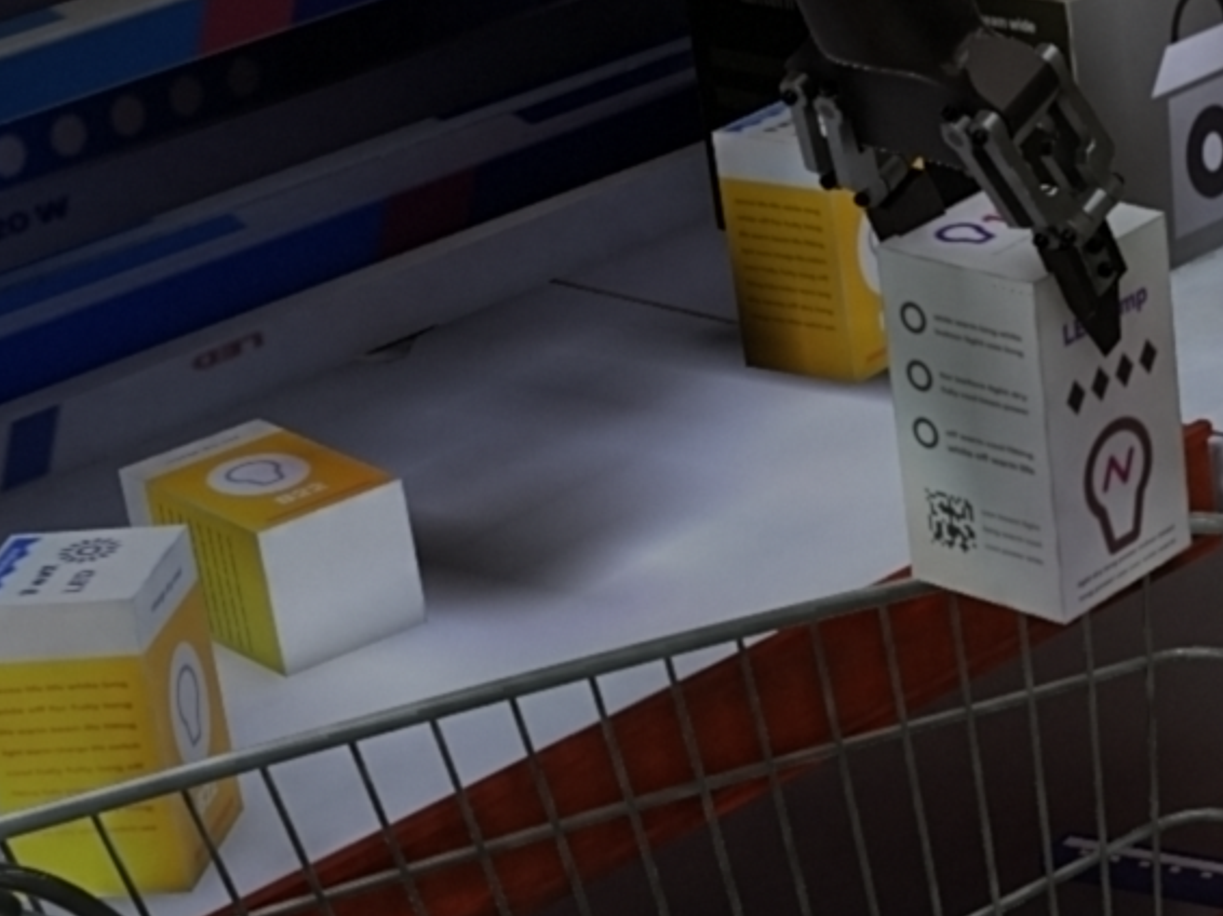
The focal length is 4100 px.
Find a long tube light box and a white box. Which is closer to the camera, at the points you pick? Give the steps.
Long tube light box: at (502, 50), depth ≈ 187.4 cm
White box: at (1062, 513), depth ≈ 128.6 cm
Depths: 128.6 < 187.4
Answer: white box
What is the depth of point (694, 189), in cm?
186.0
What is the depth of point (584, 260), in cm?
181.9
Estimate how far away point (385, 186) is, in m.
1.76
